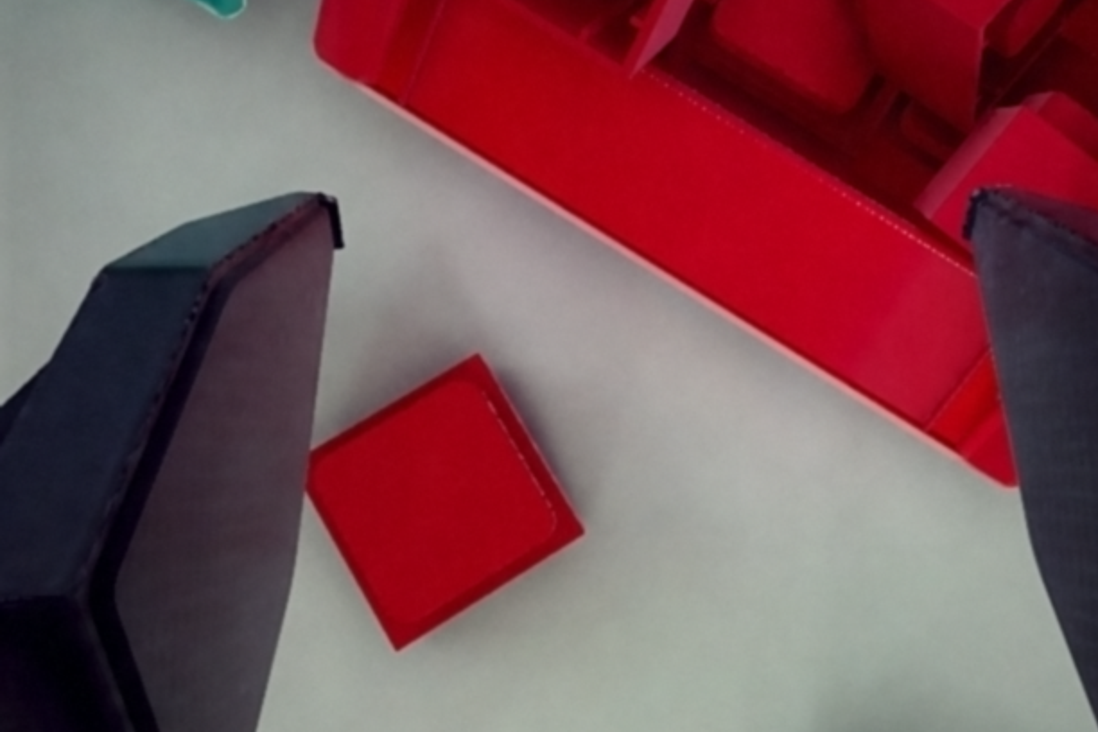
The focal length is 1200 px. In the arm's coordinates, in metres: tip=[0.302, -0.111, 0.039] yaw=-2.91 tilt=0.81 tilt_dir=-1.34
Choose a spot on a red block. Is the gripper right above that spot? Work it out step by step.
Red block: pixel (476, 506)
Where the gripper would land: (621, 361)
Offset right in the picture ≈ -0.021 m
Offset up in the picture ≈ -0.023 m
Picture right, in the arm's axes = (cos(yaw), sin(yaw)) = (cos(-2.91), sin(-2.91)) = (-0.973, -0.230)
Picture up, in the arm's axes = (-sin(yaw), cos(yaw)) = (0.230, -0.973)
Move = offset right × picture right + offset up × picture up = -0.021 × (-0.973, -0.230) + (-0.023) × (0.230, -0.973) = (0.015, 0.027) m
New position = tip + move = (0.302, -0.111) + (0.015, 0.027) = (0.317, -0.084) m
Distance to move = √(0.015² + 0.027²) = 0.031 m
Lined up (within 0.02 m)? 0.031 ≥ 0.02, so no
